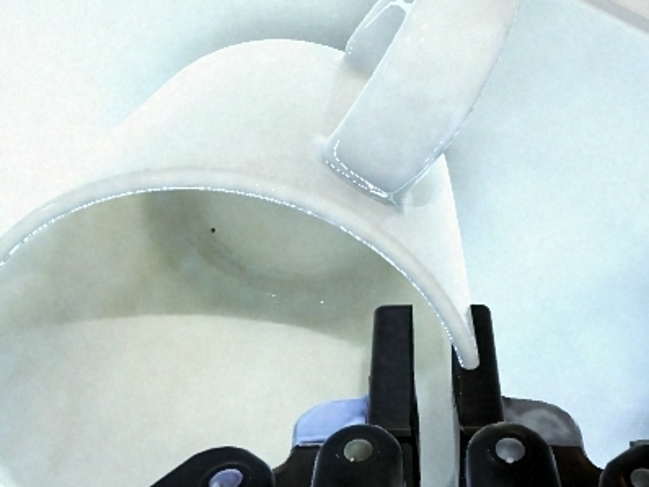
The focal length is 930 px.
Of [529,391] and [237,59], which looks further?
[529,391]

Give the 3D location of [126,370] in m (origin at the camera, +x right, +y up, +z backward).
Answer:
(-0.044, -0.029, -0.214)

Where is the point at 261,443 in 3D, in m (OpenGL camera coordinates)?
(-0.014, -0.046, -0.215)

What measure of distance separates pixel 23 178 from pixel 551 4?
0.15 m

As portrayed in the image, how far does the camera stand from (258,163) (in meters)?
0.14

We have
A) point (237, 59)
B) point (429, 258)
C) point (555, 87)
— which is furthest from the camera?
point (555, 87)

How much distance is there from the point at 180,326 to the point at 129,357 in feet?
0.07

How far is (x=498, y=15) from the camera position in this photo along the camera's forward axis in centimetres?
13.6

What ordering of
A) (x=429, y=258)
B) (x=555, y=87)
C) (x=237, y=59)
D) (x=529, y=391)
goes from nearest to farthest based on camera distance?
(x=429, y=258) < (x=237, y=59) < (x=555, y=87) < (x=529, y=391)

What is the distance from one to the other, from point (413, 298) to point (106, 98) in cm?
9.7

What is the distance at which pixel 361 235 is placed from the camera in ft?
0.47

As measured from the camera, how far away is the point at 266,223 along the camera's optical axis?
24.5 cm

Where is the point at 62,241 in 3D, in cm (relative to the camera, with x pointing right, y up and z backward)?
(-5.2, 0.0, -19.1)

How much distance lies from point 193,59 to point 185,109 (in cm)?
7.3

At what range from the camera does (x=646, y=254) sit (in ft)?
0.79

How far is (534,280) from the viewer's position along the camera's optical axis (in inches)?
9.95

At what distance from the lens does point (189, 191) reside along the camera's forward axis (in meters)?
0.24

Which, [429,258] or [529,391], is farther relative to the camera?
[529,391]

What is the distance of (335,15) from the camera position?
227mm

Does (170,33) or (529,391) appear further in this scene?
(529,391)

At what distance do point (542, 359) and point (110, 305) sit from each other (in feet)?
0.41

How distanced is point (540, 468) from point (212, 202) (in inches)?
5.46

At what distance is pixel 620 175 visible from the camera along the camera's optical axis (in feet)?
0.76
